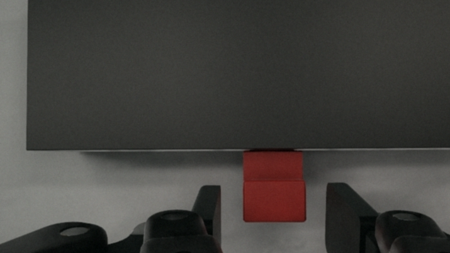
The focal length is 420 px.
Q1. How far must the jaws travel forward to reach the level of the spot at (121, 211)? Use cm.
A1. About 2.7 centimetres, forward only.

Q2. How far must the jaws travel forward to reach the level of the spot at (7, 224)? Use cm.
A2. About 2.7 centimetres, forward only.

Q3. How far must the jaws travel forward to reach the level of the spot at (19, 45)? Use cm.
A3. About 3.8 centimetres, forward only.

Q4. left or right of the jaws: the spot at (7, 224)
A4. Left, as far as I can tell.

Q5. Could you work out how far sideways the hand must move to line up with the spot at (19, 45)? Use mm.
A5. My estimate is 96 millimetres left.

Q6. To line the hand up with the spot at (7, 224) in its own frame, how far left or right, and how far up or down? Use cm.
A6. Move the gripper 9.9 centimetres left and 1.2 centimetres down.

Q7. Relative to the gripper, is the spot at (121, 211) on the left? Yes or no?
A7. yes

